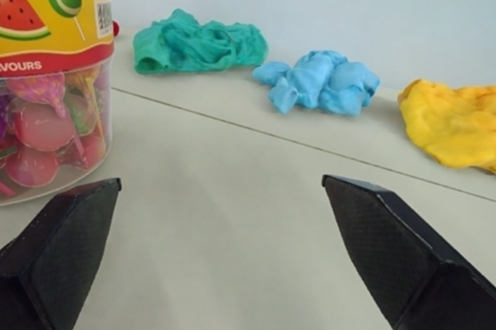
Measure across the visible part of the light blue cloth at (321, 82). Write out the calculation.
Physical span ≈ 19.3 cm
Edge pixels: (257, 80), (379, 84)
Span in pixels = sqrt((379 - 257)^2 + (84 - 80)^2) = 122 px
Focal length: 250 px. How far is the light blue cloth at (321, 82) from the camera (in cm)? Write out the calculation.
Distance from the camera = focal length * physical span / span in pixels = 250 * 19.3 / 122 = 39.5 cm
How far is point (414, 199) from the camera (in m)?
0.232
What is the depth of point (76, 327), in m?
0.108
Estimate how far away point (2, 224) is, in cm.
14.3
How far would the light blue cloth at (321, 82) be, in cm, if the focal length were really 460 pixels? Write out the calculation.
Distance from the camera = focal length * physical span / span in pixels = 460 * 19.3 / 122 = 72.8 cm
